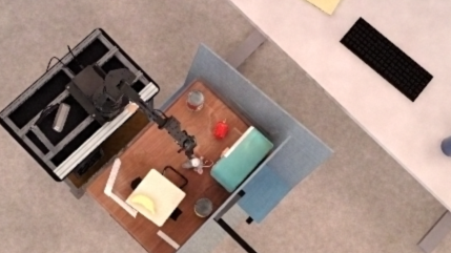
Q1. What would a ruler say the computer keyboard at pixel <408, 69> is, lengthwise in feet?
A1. roughly 1.2 ft

